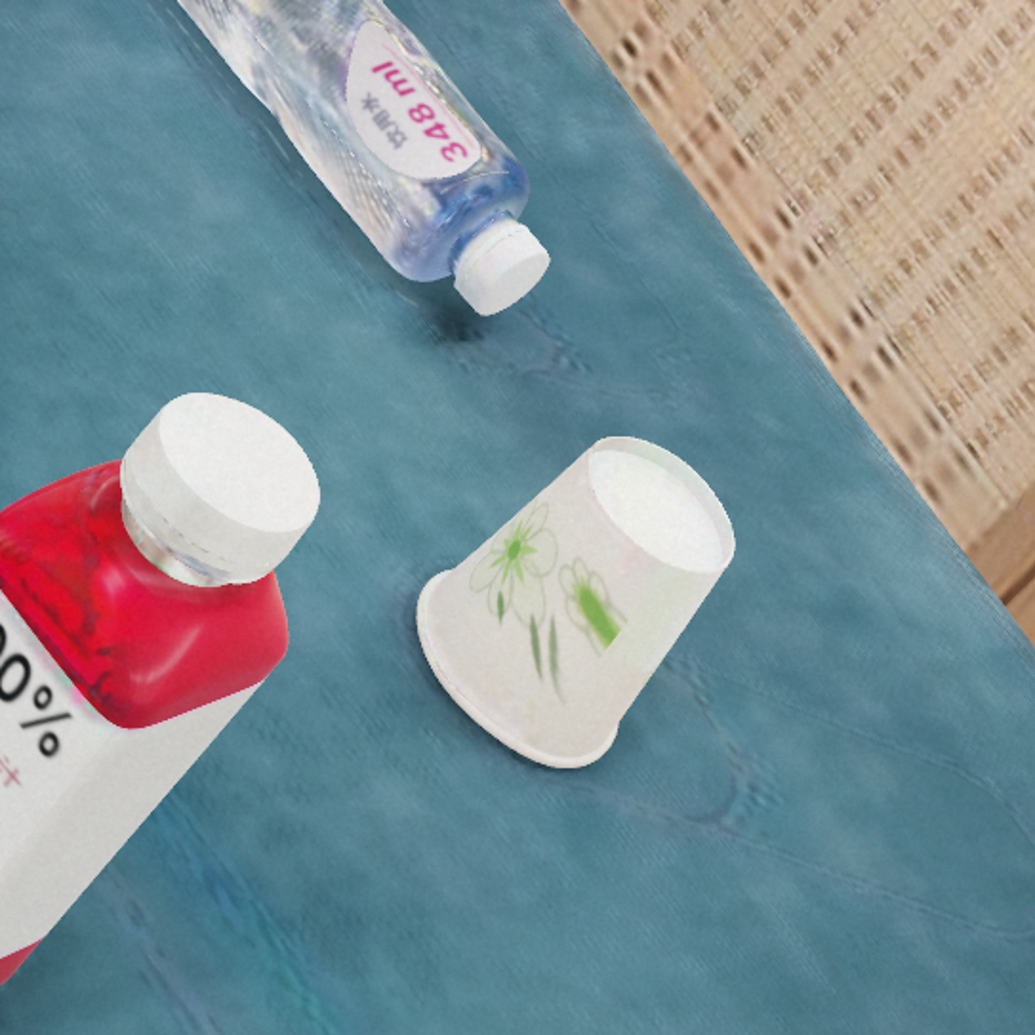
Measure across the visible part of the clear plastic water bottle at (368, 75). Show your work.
Physical span ~ 5.5 cm
Opposite edges: (291, 140), (415, 37)
Span in the image = sqrt((415 - 291)**2 + (140 - 37)**2) = 161 px
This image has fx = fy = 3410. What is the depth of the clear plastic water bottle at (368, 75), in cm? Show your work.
Depth = focal length * physical span / span in the image = 3410 * 5.5 / 161 = 116.5 cm
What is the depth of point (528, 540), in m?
1.029
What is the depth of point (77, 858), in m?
0.807
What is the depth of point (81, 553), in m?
0.749
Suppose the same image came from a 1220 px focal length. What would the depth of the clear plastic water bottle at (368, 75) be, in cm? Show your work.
Depth = focal length * physical span / span in the image = 1220 * 5.5 / 161 = 41.7 cm
